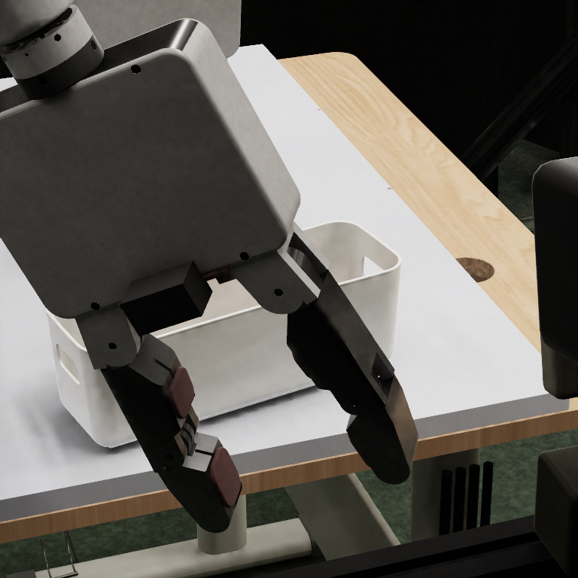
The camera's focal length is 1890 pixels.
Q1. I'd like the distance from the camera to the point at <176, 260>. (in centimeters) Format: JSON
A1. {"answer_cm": 102}

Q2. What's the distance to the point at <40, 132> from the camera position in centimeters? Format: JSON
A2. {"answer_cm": 99}

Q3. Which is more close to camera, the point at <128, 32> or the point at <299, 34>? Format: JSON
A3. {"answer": "point at <128, 32>"}

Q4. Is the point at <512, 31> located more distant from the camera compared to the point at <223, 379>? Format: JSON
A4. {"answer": true}

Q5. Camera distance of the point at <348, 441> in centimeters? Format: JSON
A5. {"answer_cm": 146}

